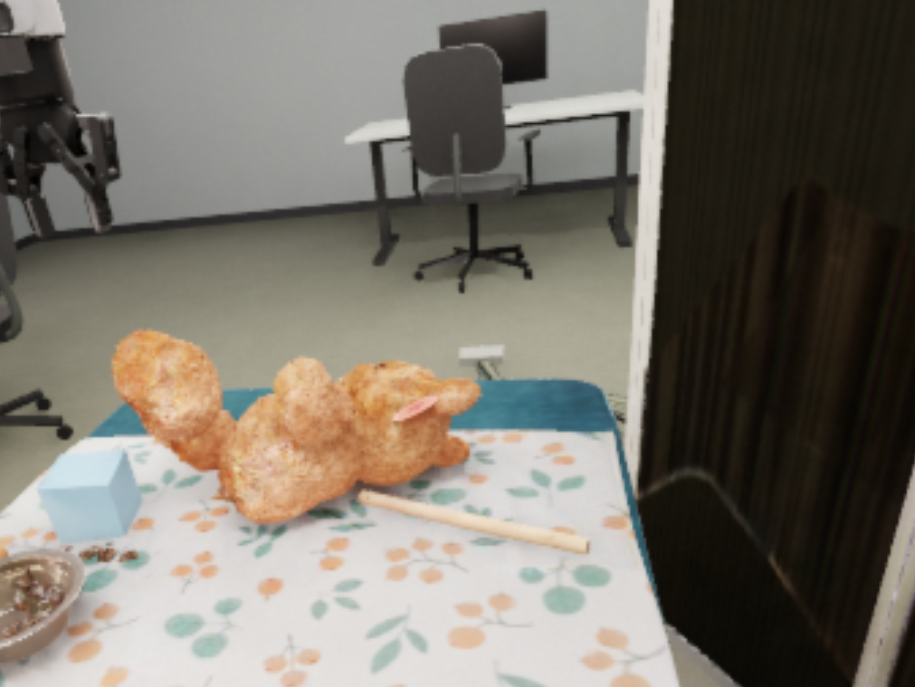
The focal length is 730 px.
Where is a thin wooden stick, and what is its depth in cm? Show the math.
Position in the image: (536, 536)
Endpoints: (358, 496), (588, 547)
Apparent size = √((588 − 358)² + (547 − 496)²) = 236 px
True size ≈ 23.4 cm
Depth = focal length × true size / apparent size = 730 × 23.4 / 236 = 72.4 cm
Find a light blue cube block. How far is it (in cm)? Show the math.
Position in the image: (88, 492)
Endpoints: (41, 501), (137, 490)
Apparent size = √((137 − 41)² + (501 − 490)²) = 97 px
True size ≈ 9.9 cm
Depth = focal length × true size / apparent size = 730 × 9.9 / 97 = 74.5 cm
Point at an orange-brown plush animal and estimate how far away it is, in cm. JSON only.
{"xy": [297, 438], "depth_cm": 68.3}
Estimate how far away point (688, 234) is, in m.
1.094
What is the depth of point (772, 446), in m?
1.034
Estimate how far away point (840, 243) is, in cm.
85.4
